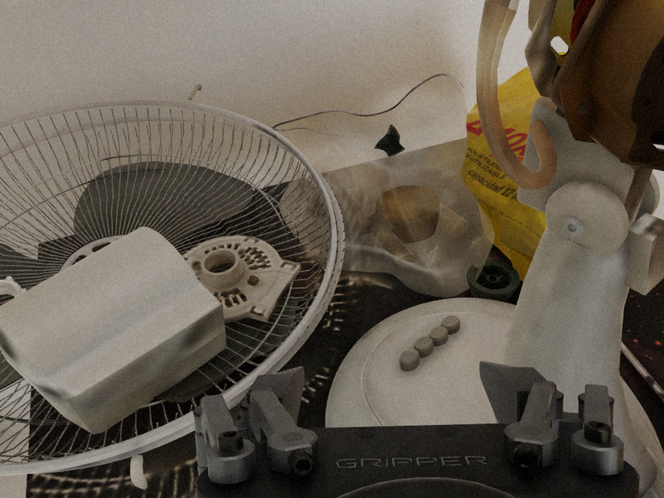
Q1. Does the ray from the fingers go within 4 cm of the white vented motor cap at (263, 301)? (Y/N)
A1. N.

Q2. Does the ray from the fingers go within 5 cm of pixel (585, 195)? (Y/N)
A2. N.

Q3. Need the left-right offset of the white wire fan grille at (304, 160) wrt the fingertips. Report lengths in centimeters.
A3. 7.1 cm to the left, approximately.

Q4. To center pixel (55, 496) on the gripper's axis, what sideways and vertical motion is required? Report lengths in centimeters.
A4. Move 23.2 cm to the left and 14.1 cm down to align with pixel (55, 496).

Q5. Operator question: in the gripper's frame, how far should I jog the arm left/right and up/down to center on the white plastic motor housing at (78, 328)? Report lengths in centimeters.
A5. The sideways and vertical offset from the gripper's axis to the white plastic motor housing at (78, 328) is 19.3 cm to the left and 1.1 cm down.

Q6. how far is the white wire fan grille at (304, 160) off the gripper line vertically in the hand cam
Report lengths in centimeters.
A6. Approximately 10.8 cm up.

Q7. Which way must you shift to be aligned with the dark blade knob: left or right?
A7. Confirmed: right.

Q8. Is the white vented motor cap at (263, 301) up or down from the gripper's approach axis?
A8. In gripper coordinates, pointing straight at the white vented motor cap at (263, 301) requires the gripper to move down.

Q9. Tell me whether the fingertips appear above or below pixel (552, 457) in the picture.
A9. The fingertips appear above pixel (552, 457) in the picture.

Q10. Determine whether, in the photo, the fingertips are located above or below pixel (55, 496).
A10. The fingertips appear above pixel (55, 496) in the photo.

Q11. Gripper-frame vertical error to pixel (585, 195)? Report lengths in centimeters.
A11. For the arm to point straight at pixel (585, 195), its up/down shift in the gripper's frame is 7.1 cm up.

